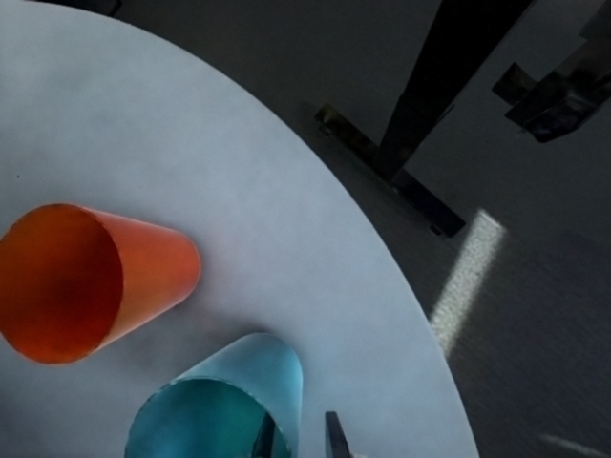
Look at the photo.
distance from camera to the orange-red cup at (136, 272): 12.2 centimetres.
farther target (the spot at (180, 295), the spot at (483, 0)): The spot at (483, 0).
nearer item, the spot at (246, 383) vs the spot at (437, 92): The spot at (246, 383).
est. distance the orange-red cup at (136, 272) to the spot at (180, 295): 5.6 centimetres.
